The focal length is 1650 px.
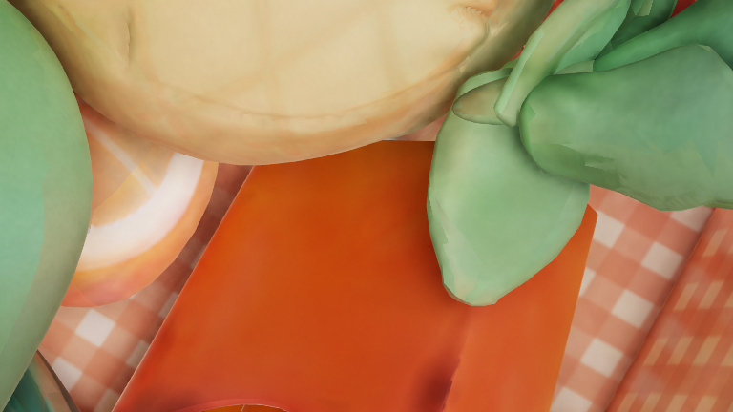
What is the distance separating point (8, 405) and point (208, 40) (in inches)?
2.82

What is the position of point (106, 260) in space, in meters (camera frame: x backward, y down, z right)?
(-0.277, 0.009, -0.044)

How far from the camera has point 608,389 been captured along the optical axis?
1.003 feet

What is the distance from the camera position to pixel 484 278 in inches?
9.38

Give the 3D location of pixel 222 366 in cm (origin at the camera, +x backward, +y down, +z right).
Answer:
(-26.7, 2.6, -2.3)

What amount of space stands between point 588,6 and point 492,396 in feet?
0.204

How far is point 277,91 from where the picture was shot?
23.1cm

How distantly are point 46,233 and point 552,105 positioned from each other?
0.237 feet

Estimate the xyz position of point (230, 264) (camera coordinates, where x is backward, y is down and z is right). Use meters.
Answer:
(-0.281, 0.010, -0.023)

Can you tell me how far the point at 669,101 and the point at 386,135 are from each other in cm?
4.7

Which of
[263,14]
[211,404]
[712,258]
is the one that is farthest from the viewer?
[712,258]

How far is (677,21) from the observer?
23.0cm

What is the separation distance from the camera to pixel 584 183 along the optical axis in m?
0.242

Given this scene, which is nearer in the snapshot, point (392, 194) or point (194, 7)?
point (194, 7)

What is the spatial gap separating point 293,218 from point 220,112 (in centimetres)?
4.8

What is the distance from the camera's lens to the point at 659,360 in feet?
0.963

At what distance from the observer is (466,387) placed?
0.809 ft

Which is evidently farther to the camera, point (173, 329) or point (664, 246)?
point (664, 246)

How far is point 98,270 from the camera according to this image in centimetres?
27.8

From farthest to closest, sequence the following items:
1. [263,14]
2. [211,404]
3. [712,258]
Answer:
[712,258], [211,404], [263,14]

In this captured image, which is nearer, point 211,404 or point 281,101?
point 281,101

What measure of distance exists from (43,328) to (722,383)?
10.6 centimetres

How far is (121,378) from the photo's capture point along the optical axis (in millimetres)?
304
